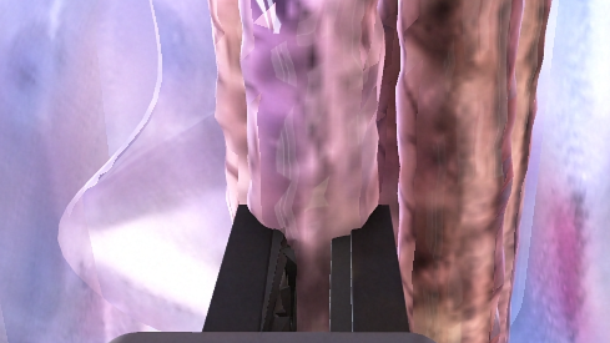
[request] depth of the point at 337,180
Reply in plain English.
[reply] 13 centimeters or so.
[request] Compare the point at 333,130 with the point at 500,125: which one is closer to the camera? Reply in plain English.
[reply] the point at 333,130
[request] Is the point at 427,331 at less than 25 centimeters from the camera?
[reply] Yes
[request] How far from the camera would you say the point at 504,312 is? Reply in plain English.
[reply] Close to 18 centimeters.
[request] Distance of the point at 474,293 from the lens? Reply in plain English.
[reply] 16 centimeters, roughly.
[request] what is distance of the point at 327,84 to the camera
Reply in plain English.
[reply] Close to 12 centimeters.
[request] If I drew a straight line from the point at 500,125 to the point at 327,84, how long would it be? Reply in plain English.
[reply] approx 4 centimeters
